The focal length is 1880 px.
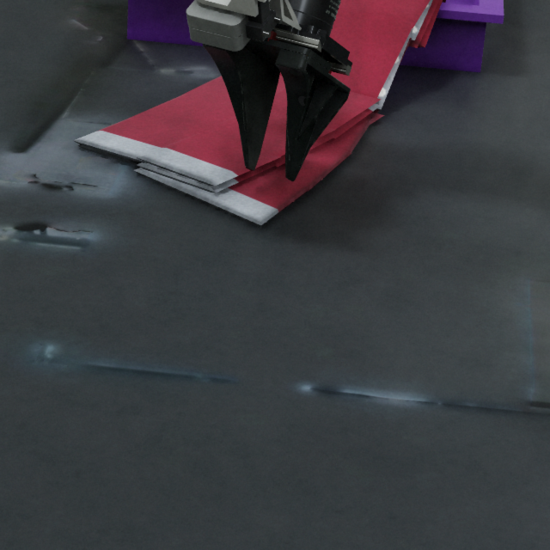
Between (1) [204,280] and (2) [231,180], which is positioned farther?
(2) [231,180]

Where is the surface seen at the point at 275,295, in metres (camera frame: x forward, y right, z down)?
(1.272, 0.000, 0.014)

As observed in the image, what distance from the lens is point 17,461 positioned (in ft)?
3.48

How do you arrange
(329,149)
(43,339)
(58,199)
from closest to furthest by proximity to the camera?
(43,339) < (58,199) < (329,149)

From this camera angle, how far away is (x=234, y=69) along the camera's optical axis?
134.9cm

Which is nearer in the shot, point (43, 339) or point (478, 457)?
point (478, 457)

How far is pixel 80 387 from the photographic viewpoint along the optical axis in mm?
1142

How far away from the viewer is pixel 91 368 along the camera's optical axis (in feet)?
3.82

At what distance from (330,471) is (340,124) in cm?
51.5

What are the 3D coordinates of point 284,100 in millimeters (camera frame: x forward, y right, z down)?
(1565, 8, -146)

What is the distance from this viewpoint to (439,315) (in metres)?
1.26

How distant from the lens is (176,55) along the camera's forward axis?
1.69 meters

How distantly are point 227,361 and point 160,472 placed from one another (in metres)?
0.14

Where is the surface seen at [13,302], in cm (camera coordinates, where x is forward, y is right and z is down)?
(123.6, -17.2, 1.8)

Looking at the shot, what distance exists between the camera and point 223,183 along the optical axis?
4.639ft

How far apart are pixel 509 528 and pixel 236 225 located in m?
0.41

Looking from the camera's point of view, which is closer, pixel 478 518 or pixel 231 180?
pixel 478 518

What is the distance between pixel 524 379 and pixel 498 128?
0.44 metres

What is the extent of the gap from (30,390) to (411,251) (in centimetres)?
33.7

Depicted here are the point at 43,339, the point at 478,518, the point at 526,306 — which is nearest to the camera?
the point at 478,518

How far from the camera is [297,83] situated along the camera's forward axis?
132.8 cm

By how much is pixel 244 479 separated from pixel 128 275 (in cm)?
26.6

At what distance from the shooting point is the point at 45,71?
163.3cm
